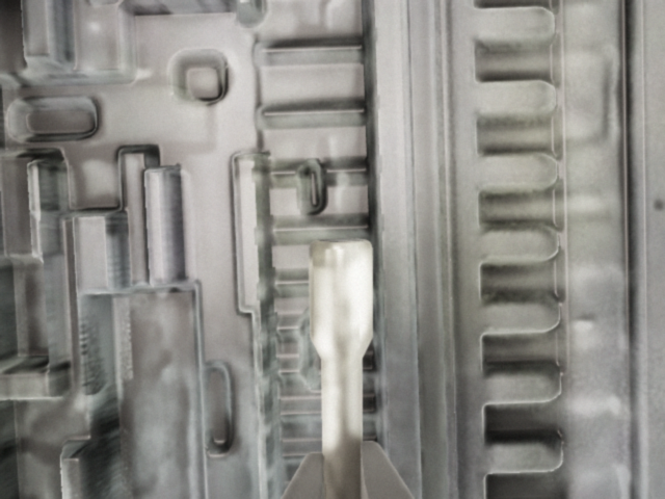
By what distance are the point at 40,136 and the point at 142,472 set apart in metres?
0.100

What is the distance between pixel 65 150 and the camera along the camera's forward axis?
166 mm

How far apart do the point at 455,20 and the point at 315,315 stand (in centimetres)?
10.1

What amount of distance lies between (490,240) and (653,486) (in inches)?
3.26

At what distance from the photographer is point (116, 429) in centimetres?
17.6

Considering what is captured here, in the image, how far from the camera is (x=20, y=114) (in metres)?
0.169

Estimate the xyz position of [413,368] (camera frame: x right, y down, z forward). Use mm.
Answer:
(21, 31, 158)

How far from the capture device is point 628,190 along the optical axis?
6.67 inches

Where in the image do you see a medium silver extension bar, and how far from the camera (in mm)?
[349, 327], 101 mm

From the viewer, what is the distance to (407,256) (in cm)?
15.7

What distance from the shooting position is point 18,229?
0.163 meters

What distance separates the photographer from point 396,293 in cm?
15.8

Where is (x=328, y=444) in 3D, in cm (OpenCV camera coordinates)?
(-0.1, 3.4, 10.6)

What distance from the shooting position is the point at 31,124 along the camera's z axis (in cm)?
17.0

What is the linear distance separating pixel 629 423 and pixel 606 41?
0.108 metres
